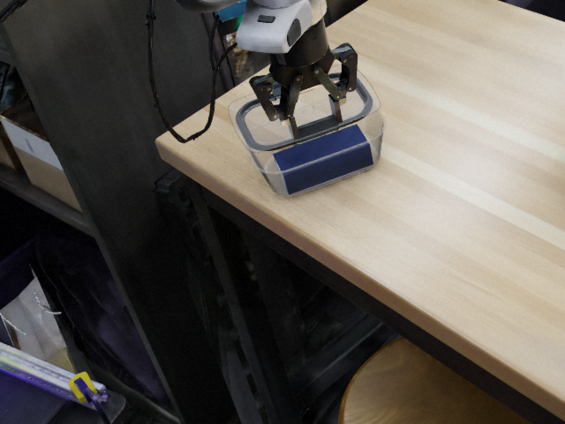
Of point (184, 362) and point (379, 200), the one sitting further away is point (184, 362).
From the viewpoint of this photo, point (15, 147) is 195 cm away.
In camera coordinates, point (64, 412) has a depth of 127 cm.
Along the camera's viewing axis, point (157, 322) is 204 cm out.
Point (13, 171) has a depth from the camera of 207 cm.
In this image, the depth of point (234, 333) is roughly 200 cm.
